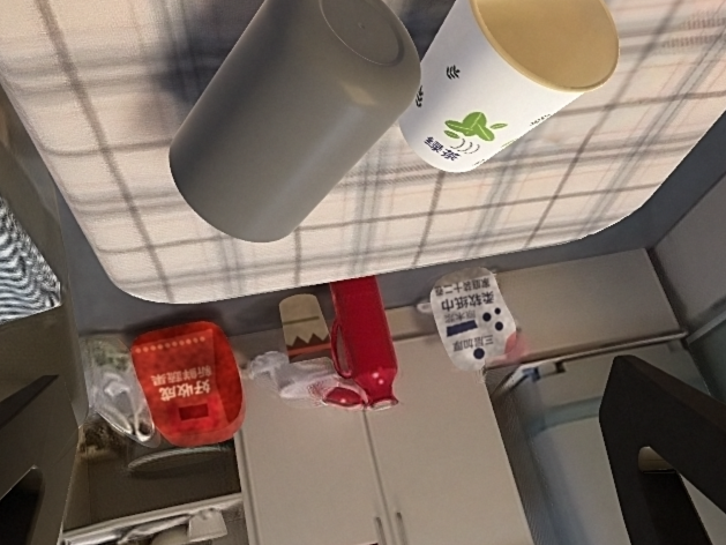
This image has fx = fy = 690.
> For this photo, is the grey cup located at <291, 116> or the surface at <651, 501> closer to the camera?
Comparing the grey cup located at <291, 116> and the surface at <651, 501>, the smaller distance from the camera belongs to the surface at <651, 501>.
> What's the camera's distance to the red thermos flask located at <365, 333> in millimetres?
From the viewpoint of this photo, the red thermos flask located at <365, 333> is 1646 mm away.
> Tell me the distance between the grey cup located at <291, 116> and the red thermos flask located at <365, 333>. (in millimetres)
Measured in 3D, the distance from the grey cup located at <291, 116> to the red thermos flask located at <365, 333> is 1402 mm.
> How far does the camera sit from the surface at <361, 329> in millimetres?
The camera is separated from the surface at <361, 329> by 1651 mm.
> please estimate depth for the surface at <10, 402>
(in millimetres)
The range from the camera to the surface at <10, 402> is 97 mm.
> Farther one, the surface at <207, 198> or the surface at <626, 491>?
Of the surface at <207, 198> and the surface at <626, 491>, the more distant from the viewpoint is the surface at <207, 198>.
